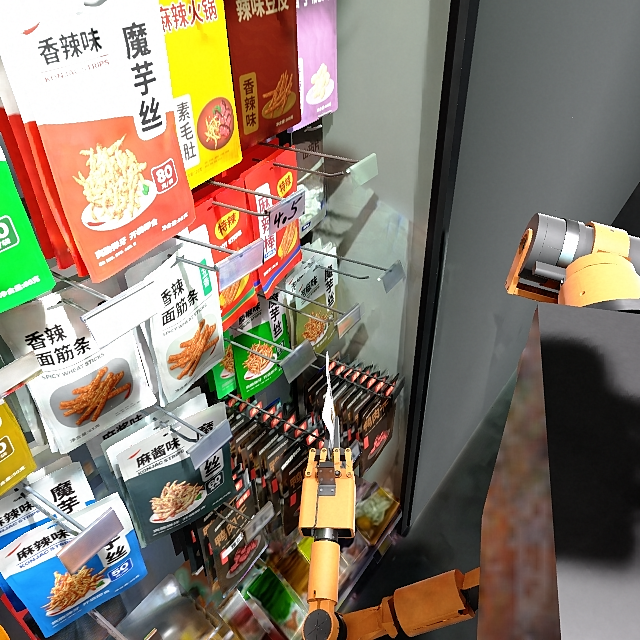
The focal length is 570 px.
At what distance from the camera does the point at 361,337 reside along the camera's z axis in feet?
5.123

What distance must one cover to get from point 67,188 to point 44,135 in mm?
58

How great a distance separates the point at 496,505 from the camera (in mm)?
487

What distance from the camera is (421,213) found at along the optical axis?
1.246 metres

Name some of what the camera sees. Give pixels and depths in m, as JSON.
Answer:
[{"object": "large red snack packet", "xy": [103, 143], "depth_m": 0.617}, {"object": "black snack packet", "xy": [386, 392], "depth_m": 1.472}]

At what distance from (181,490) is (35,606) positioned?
276mm

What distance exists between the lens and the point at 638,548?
0.875 feet

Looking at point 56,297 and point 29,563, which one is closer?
point 56,297

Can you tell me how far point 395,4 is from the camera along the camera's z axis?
1.051 metres

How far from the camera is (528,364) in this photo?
423 mm

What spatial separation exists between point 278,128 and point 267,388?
86.3 centimetres

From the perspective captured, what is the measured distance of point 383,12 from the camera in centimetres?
107.2

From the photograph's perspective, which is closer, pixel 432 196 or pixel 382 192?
pixel 432 196

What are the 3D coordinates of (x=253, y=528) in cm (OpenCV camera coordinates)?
(-12.9, 40.3, 111.1)

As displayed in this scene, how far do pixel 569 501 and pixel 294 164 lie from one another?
976mm

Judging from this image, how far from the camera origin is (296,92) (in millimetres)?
1028

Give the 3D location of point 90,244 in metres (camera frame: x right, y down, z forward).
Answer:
(-0.256, -0.084, 0.641)

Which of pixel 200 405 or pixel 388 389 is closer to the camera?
pixel 200 405
